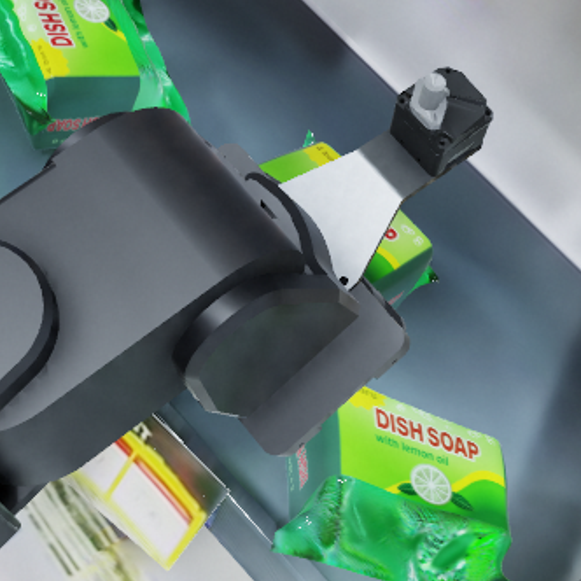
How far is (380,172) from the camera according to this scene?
40.1 centimetres

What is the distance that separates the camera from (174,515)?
0.592 meters

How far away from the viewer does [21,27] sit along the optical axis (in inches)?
25.45

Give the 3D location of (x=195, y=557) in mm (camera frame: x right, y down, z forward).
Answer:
(-76, 212, 888)

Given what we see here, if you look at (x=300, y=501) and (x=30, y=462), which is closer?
(x=30, y=462)

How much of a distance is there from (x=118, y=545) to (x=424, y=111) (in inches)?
22.54

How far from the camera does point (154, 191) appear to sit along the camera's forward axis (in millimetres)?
309

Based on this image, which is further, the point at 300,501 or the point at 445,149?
the point at 300,501

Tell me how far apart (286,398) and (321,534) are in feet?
0.471

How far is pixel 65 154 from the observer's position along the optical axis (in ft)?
1.028

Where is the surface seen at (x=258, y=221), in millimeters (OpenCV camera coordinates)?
(-9, -19, 315)

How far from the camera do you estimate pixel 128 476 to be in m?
0.601

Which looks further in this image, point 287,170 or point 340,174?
point 287,170

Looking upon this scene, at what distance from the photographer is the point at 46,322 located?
283 millimetres

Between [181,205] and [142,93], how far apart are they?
366 millimetres

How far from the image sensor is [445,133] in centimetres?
38.6
